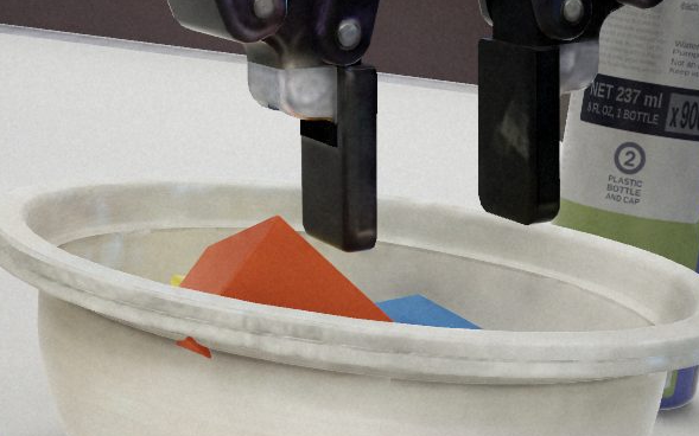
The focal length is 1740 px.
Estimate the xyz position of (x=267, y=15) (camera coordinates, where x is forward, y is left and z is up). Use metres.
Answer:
(0.322, 0.015, 0.037)

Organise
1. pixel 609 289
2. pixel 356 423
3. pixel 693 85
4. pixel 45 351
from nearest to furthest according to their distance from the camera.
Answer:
pixel 356 423, pixel 45 351, pixel 609 289, pixel 693 85

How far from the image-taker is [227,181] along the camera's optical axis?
0.424 metres

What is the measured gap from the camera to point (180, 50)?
4.767 feet

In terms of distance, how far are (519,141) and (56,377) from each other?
4.22 inches

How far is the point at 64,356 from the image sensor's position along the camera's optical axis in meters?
0.332

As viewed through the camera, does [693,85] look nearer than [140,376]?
No

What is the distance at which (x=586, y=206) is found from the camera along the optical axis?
1.618 ft

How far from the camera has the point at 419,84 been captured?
1.468 m

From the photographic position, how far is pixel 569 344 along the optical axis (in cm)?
29.6

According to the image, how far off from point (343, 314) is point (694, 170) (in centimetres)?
19.3

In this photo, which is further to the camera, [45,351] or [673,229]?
[673,229]

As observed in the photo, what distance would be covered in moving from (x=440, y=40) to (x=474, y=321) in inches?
41.90

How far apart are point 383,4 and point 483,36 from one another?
89mm

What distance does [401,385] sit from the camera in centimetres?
30.1

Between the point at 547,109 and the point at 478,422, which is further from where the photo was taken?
the point at 547,109

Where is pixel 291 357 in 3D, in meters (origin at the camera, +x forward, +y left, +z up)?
(0.299, 0.010, -0.024)

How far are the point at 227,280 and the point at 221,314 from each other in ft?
0.072

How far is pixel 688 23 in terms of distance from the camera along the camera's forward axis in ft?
1.565

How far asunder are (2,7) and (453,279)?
3.568 ft

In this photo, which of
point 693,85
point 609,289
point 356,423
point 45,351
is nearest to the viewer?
point 356,423

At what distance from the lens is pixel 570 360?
29.7cm

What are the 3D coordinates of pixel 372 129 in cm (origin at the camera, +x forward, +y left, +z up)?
(34.1, -0.4, 1.7)
